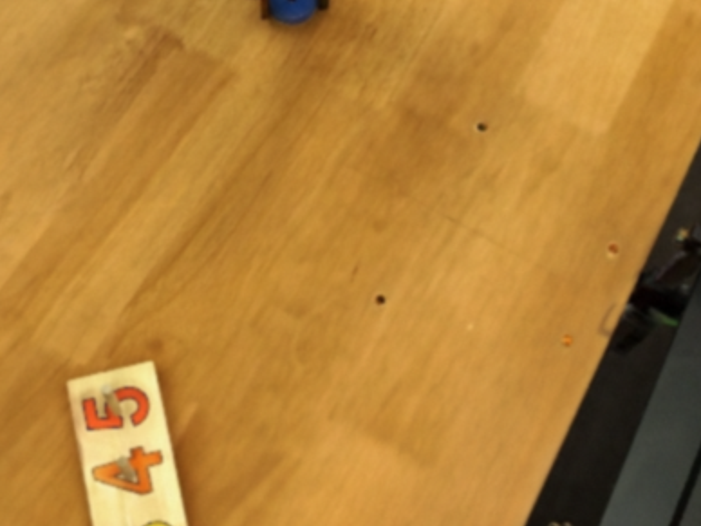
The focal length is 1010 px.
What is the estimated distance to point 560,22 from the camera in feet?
2.589

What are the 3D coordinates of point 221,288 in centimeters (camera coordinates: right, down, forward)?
(-8.7, 1.7, 68.8)

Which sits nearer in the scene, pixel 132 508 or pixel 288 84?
pixel 132 508

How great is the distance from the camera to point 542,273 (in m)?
0.710

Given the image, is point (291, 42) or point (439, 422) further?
point (291, 42)

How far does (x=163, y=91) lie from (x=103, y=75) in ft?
0.147

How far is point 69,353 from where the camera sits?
665 mm

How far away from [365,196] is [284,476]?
0.672 ft

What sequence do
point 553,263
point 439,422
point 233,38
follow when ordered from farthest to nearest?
point 233,38
point 553,263
point 439,422

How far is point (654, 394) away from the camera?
68.0cm

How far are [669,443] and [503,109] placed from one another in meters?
0.271

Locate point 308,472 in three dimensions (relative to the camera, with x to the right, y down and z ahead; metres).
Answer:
(-0.027, 0.133, 0.648)

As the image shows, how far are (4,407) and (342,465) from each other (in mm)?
216

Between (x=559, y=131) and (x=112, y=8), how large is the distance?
0.348 m

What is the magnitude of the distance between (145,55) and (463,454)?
369 mm

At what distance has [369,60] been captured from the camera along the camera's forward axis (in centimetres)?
76.3

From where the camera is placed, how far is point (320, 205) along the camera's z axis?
2.350ft

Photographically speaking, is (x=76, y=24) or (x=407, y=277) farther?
(x=76, y=24)

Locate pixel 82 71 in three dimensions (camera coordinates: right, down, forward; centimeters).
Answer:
(-19.5, -13.9, 74.1)

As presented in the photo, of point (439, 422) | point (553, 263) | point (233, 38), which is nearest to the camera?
point (439, 422)

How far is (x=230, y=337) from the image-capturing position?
67.6cm

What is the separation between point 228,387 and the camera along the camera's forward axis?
664 mm

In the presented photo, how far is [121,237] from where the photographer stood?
69.7 cm
